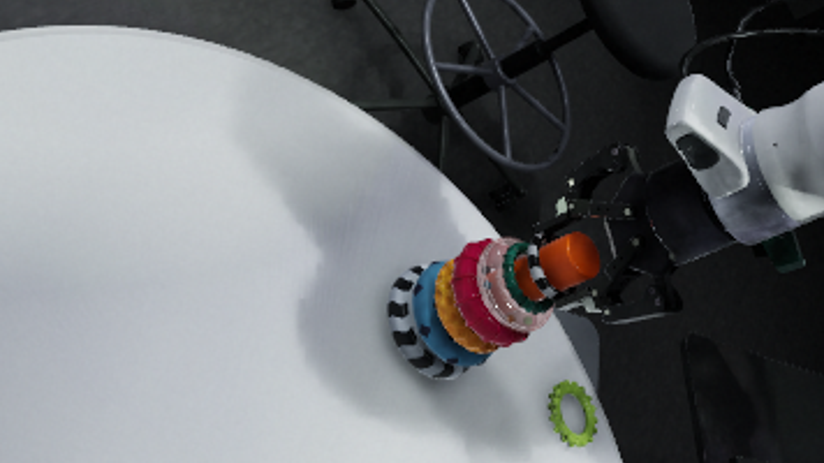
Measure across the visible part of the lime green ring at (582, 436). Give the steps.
Physical size ≈ 6.5 cm
Edges: (571, 381), (571, 446)
Size in the image = 446 − 381 = 65 px
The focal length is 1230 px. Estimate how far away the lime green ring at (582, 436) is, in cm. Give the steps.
Depth = focal length × physical size / size in the image = 1230 × 6.5 / 65 = 123.0 cm
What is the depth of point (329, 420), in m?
0.98
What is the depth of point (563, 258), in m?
0.98
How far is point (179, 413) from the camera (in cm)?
87.7
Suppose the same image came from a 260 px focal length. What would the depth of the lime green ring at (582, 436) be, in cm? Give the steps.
Depth = focal length × physical size / size in the image = 260 × 6.5 / 65 = 26.0 cm
